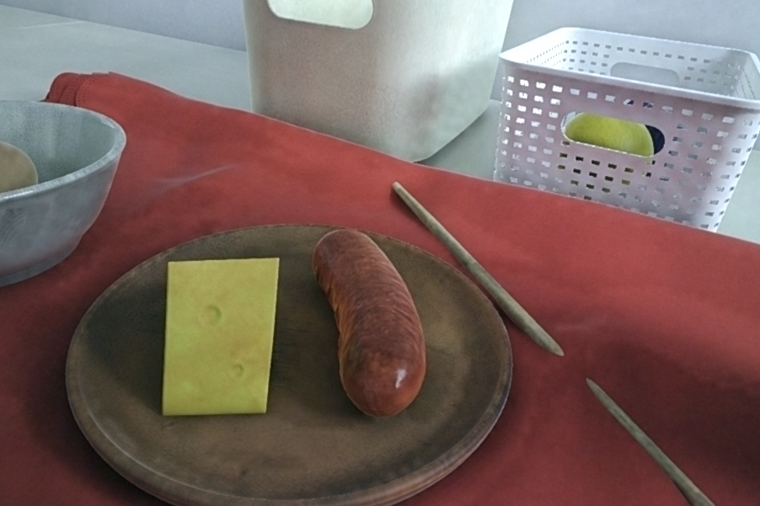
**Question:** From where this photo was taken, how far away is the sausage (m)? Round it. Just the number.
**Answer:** 0.17

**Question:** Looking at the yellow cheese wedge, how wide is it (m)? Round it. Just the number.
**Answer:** 0.03

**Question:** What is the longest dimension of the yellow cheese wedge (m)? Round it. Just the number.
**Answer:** 0.05

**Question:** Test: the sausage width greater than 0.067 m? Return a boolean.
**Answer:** false

